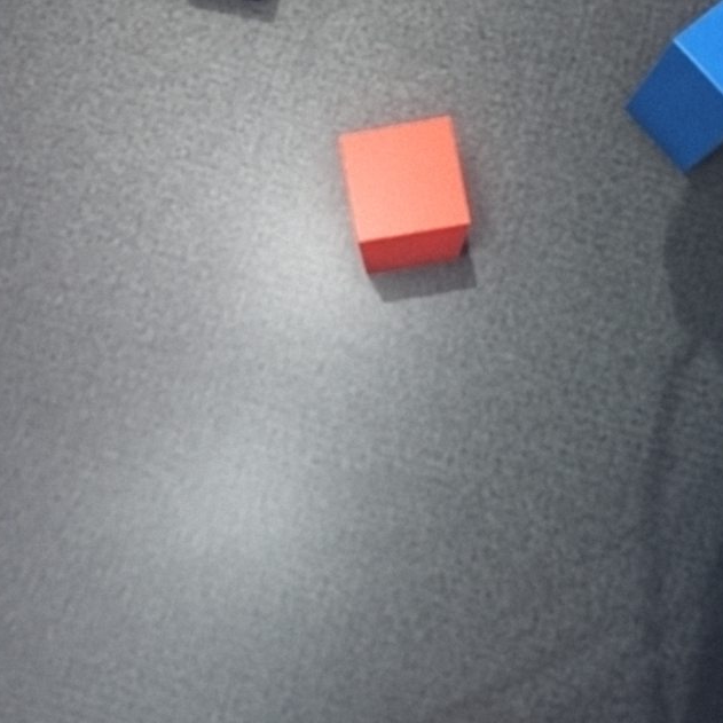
[request] From where this photo was taken, how far away is the surface at [511, 198]? Give it in m. Leave out the unit.
[reply] 0.155
[request] Report the depth value at the red cube near [421, 217]. Give it in m. Leave out the unit.
[reply] 0.127
[request] What's the depth to the surface at [431, 21]? Give it in m. Leave out the unit.
[reply] 0.164
[request] Which sits in front relative to the camera, the surface at [171, 597] or the blue cube near [713, 83]?
[reply] blue cube near [713, 83]
[request] How far is the surface at [463, 474] from me, looking through this camera? Give it in m. Leave out the unit.
[reply] 0.147
[request] I want to know how far the surface at [226, 393] is from the camera. Give it in m. Leave out the unit.
[reply] 0.157
